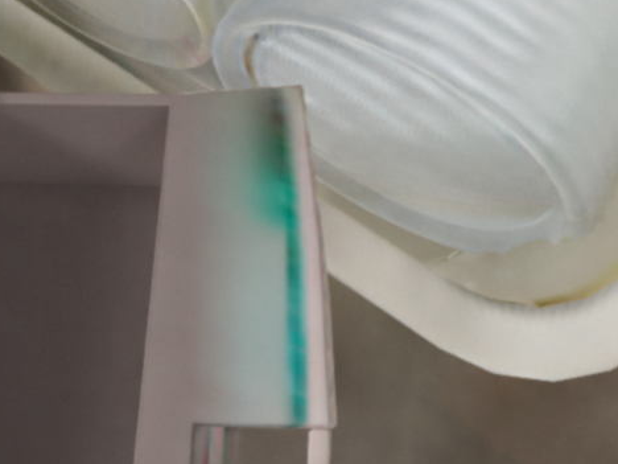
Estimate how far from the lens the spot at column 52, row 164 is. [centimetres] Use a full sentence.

In camera coordinates, the spot at column 52, row 164 has a depth of 14.8 cm.

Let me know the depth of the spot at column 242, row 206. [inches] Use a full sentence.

In this image, the depth of the spot at column 242, row 206 is roughly 4.4 in.

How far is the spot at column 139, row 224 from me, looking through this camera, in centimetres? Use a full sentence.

In this image, the depth of the spot at column 139, row 224 is roughly 15.7 cm.

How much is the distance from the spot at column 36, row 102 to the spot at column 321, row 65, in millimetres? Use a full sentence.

Measured in 3D, the distance from the spot at column 36, row 102 to the spot at column 321, row 65 is 98 mm.

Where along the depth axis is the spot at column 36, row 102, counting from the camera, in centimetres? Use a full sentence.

In camera coordinates, the spot at column 36, row 102 has a depth of 11.8 cm.

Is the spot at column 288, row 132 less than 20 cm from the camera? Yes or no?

Yes.

